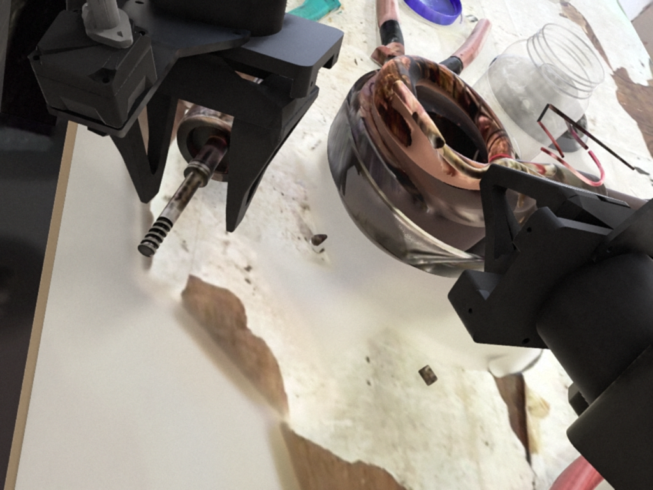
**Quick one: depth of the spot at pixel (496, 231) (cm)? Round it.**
about 31 centimetres

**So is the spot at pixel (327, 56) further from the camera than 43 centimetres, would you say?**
nope

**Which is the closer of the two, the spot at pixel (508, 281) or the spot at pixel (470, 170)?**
the spot at pixel (508, 281)

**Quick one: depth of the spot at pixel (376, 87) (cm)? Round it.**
about 36 centimetres

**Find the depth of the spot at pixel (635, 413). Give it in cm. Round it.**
about 20 centimetres

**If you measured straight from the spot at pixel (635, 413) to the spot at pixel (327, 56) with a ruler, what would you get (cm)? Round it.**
about 18 centimetres

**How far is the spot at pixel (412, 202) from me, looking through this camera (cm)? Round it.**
about 35 centimetres

